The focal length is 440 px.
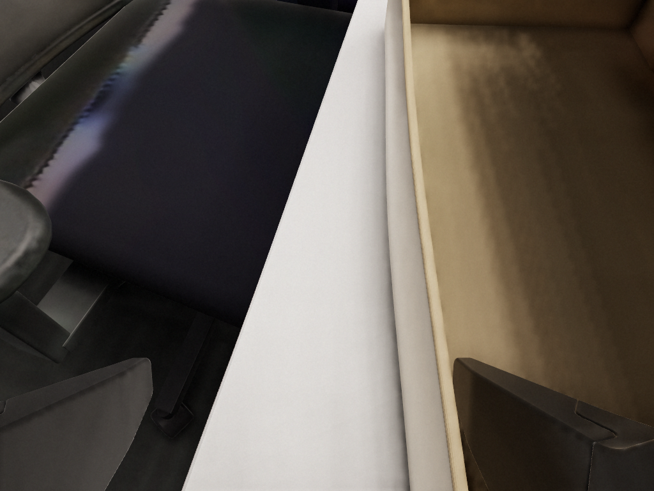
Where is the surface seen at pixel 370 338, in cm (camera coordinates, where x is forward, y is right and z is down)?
(13.9, 1.4, 2.9)

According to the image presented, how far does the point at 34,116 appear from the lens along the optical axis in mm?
497

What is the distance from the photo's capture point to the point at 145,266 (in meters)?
0.402

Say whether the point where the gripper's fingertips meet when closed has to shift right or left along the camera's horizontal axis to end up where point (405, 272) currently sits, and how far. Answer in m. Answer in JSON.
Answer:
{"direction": "right", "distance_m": 0.028}

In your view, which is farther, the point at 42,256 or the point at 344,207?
the point at 42,256

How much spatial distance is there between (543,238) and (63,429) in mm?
149

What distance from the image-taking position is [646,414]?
0.124 m

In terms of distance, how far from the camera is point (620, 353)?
13.3cm

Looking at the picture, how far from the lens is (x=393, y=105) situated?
6.24 inches

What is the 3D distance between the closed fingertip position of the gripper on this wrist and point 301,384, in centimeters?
1.8

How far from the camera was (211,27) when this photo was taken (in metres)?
0.586

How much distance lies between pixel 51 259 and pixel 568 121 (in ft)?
3.602

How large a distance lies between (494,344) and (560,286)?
0.033m

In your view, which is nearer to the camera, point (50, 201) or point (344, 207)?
point (344, 207)

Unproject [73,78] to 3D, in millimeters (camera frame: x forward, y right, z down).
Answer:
(532, -306, -201)

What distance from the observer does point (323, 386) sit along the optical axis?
0.131 metres

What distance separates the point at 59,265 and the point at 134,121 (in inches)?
26.15

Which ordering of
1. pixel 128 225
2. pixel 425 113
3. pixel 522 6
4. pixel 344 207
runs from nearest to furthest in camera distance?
pixel 344 207, pixel 425 113, pixel 522 6, pixel 128 225

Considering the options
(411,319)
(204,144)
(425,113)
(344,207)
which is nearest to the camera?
(411,319)

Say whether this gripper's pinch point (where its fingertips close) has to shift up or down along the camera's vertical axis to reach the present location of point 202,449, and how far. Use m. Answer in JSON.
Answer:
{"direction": "down", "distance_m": 0.021}

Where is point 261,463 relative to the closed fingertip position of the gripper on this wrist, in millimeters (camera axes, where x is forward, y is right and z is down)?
(5, -11, 25)

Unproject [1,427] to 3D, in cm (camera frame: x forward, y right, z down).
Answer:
(6.7, -5.0, 2.8)

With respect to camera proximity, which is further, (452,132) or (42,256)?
(42,256)

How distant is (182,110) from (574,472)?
51.4 centimetres

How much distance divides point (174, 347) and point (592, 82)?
86.4cm

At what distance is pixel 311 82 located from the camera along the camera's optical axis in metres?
0.527

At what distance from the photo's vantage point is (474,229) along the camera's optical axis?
15.7 cm
